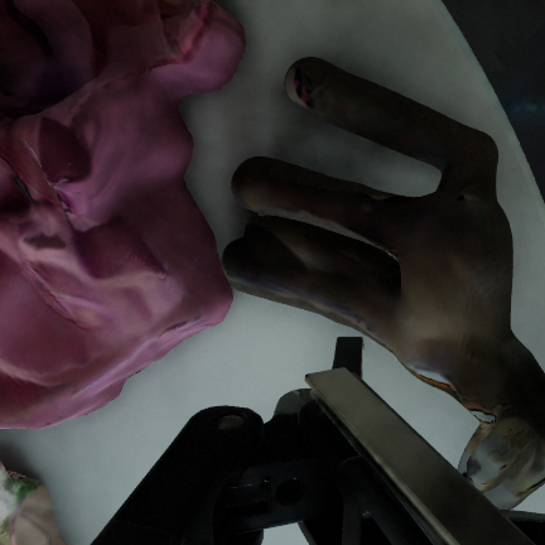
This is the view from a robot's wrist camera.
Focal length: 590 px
Relative to the jaws and in their own frame, the pink cloth at pixel (x=4, y=217) is 17.3 cm to the left, 2.7 cm up and 7.7 cm forward.
Measured left/right from the fingertips, point (x=353, y=22) sits 3.4 cm to the left.
To line the gripper up with point (x=61, y=401), it needs to move 16.6 cm to the left.
